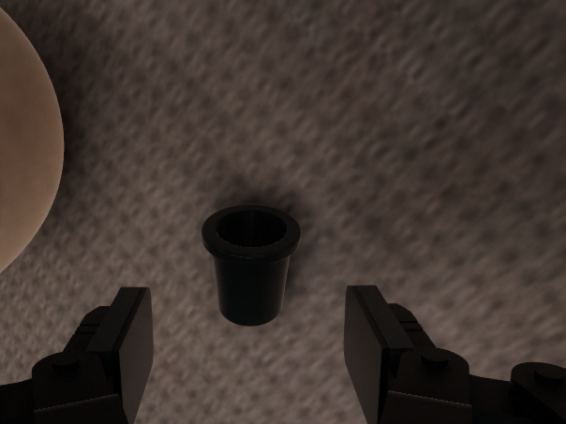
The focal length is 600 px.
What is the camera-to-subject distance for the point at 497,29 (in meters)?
0.153

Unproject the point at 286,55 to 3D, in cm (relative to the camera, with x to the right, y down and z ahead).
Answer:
(0.1, -4.6, 17.5)

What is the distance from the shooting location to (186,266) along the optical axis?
21.2cm

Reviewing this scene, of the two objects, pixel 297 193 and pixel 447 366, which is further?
pixel 297 193

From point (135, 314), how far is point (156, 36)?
99mm

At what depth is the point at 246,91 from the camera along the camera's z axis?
18.3 centimetres

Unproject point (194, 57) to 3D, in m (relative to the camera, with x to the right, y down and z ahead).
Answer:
(-0.028, -0.048, 0.186)

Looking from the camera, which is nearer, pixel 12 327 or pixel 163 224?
pixel 163 224

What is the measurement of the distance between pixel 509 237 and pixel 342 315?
0.187ft

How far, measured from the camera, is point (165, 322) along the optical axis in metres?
0.223

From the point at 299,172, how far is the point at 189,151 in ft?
0.128

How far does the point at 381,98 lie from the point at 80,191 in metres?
0.118

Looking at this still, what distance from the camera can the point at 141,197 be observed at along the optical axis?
210mm

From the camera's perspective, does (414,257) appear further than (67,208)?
No

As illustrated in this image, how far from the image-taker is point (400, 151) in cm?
17.1

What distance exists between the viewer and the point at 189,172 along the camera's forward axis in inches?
7.85

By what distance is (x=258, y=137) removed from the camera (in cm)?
18.6
